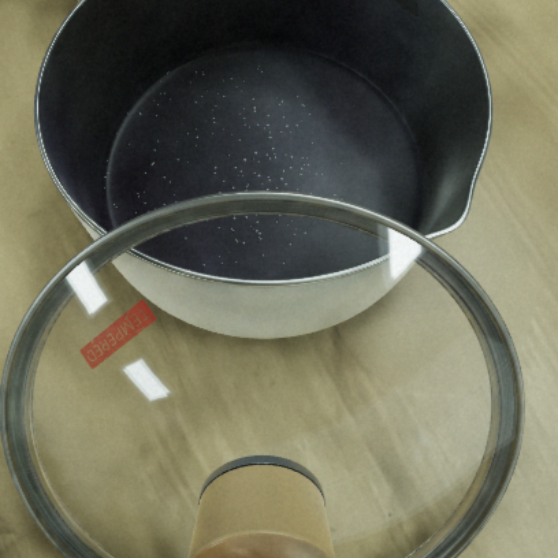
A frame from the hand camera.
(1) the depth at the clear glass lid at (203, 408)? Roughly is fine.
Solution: 13 cm.
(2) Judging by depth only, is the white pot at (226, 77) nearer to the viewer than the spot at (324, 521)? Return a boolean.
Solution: False
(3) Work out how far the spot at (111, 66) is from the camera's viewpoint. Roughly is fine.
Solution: 21 cm.
